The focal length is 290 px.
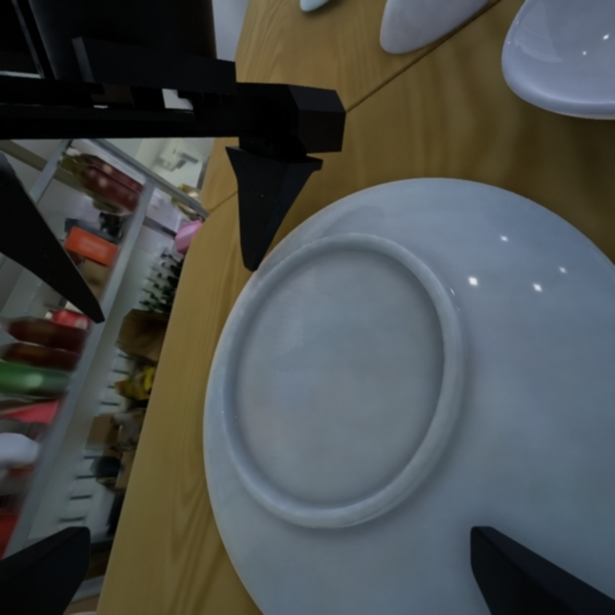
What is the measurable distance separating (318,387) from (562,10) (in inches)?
6.62

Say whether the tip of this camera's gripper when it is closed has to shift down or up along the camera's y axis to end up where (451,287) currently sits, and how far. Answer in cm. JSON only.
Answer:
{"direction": "up", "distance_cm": 6.2}

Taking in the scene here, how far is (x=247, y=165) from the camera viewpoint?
0.540 feet

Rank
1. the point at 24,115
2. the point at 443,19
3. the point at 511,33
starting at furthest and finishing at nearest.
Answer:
the point at 443,19 → the point at 511,33 → the point at 24,115

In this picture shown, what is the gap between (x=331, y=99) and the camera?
146 mm

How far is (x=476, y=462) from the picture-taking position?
0.265ft

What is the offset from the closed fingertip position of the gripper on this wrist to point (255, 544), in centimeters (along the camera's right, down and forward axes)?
(-1.5, 4.3, 5.4)

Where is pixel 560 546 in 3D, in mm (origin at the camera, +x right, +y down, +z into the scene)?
(61, 58, 70)

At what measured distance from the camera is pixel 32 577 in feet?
0.167

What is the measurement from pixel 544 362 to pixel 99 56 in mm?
154

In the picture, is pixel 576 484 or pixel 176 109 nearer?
pixel 576 484

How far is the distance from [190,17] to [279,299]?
0.364 ft

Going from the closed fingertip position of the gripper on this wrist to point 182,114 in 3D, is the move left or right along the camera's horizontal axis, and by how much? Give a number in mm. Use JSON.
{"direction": "left", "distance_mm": 43}

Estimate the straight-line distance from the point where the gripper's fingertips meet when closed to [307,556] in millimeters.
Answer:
49

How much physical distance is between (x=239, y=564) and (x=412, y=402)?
11.0cm

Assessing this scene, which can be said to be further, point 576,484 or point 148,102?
point 148,102

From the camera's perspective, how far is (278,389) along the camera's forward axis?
0.430ft

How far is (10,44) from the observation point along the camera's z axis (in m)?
0.115

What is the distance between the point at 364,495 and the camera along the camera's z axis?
0.094 m

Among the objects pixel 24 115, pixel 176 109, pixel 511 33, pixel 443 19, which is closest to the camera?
pixel 24 115

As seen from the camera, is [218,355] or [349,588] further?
[218,355]

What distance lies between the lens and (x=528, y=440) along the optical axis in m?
0.077

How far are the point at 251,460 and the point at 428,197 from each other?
0.466 ft

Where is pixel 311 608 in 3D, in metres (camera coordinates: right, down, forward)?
(0.001, 0.103, 0.099)

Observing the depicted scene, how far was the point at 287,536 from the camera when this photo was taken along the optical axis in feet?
0.355

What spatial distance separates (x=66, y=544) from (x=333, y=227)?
5.77 inches

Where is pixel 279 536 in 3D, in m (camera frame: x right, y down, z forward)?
(-0.011, 0.088, 0.110)
